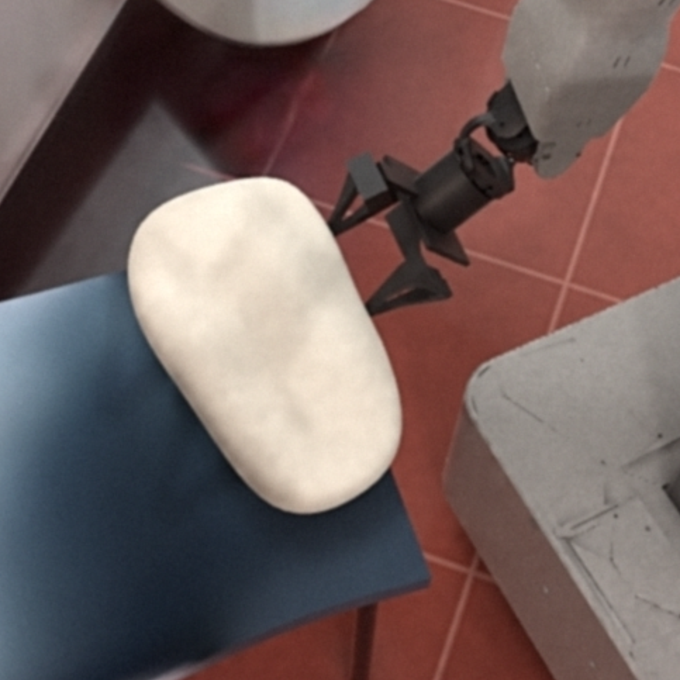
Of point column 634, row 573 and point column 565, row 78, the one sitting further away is point column 634, row 573.
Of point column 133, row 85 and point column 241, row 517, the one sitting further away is point column 133, row 85.
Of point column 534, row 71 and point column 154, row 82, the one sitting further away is point column 154, row 82.
